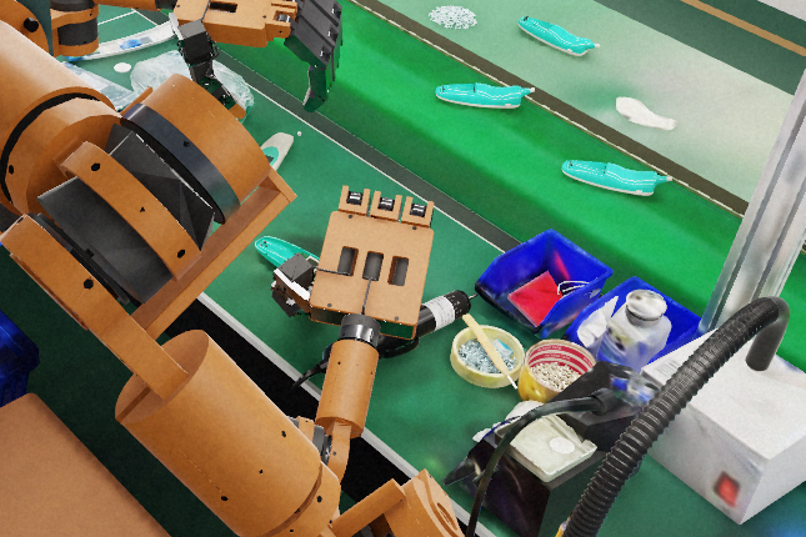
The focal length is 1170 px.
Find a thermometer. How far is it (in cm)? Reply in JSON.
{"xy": [577, 44], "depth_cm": 194.8}
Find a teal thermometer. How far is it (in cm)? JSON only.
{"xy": [482, 91], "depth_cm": 180.3}
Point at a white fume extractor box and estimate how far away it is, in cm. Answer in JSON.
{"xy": [711, 432], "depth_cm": 117.6}
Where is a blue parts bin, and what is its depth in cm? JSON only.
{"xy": [534, 255], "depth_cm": 146.0}
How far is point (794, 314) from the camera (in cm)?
147.4
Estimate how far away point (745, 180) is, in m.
1.702
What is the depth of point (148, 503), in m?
2.066
